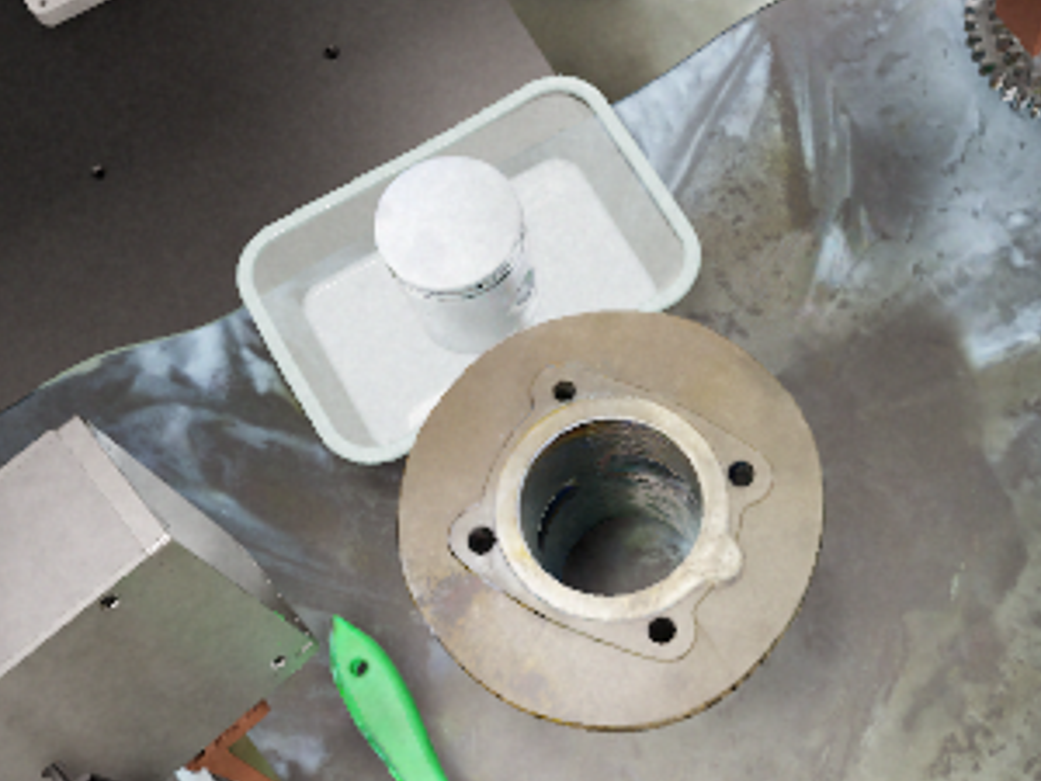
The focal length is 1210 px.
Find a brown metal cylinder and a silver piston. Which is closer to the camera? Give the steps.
Brown metal cylinder: pixel (695, 470), depth ≈ 37.3 cm
Silver piston: pixel (480, 286), depth ≈ 45.3 cm
Comparison: 37.3 < 45.3
Answer: brown metal cylinder
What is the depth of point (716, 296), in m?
0.51
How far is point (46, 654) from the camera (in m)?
0.26
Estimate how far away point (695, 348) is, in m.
0.39
